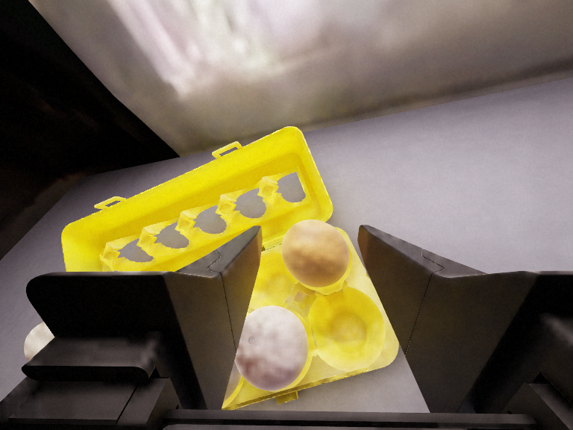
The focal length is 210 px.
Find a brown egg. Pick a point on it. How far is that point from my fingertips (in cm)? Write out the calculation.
Where the fingertips would meet: at (310, 235), depth ≈ 11.3 cm
Brown egg: at (317, 242), depth ≈ 11.9 cm
Ahead = object depth - fingertip depth = 11.9 - 11.3 = 0.6 cm
Right of the fingertips ≈ 0.5 cm
Down from the fingertips ≈ 0.5 cm
Total distance = sqrt(ahead^2 + right^2 + down^2) = sqrt(0.6^2 + 0.5^2 + 0.5^2) = 0.9 cm
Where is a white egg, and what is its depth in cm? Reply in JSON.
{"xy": [271, 337], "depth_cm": 10.1}
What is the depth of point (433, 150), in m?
0.207
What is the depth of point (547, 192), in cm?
15.2
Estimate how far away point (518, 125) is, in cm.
19.2
